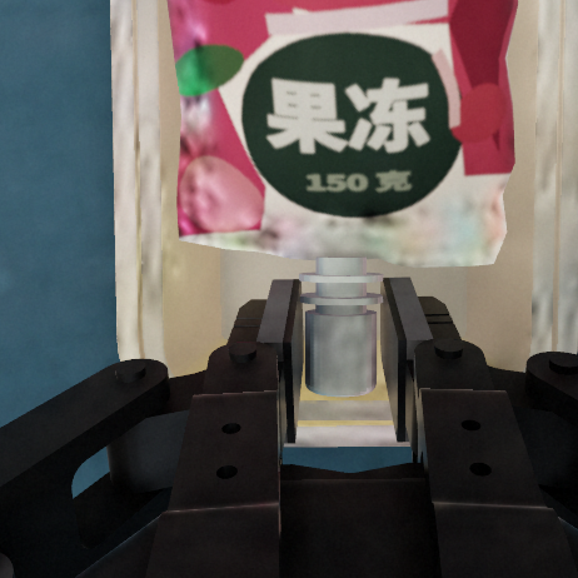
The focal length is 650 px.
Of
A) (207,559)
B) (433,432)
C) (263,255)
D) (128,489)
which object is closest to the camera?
(207,559)

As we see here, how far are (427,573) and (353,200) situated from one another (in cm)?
9.2

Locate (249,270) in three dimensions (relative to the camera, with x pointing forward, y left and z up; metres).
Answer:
(0.223, 0.013, 0.006)

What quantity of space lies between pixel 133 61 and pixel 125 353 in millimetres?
82

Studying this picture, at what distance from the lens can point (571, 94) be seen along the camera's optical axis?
0.571ft

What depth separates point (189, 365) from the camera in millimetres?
200

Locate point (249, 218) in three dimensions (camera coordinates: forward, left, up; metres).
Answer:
(0.157, 0.009, 0.017)

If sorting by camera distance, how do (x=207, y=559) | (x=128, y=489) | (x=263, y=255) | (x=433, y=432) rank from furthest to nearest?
(x=263, y=255) → (x=128, y=489) → (x=433, y=432) → (x=207, y=559)

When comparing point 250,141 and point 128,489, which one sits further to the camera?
point 250,141

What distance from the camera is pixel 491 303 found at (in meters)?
0.204

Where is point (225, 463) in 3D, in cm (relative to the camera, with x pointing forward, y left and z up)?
(8.0, 0.7, -2.1)

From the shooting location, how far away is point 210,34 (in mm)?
149

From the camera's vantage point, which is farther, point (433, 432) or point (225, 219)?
point (225, 219)

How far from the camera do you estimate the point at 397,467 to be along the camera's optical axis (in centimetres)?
8.9

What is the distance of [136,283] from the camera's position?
7.33 inches

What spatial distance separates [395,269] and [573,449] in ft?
0.391

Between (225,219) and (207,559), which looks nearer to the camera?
(207,559)

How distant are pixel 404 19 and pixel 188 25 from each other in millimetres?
54

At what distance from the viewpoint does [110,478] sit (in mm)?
117

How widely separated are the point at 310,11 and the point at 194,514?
0.333 feet

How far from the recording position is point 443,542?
0.063 meters

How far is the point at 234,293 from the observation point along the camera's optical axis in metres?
0.224
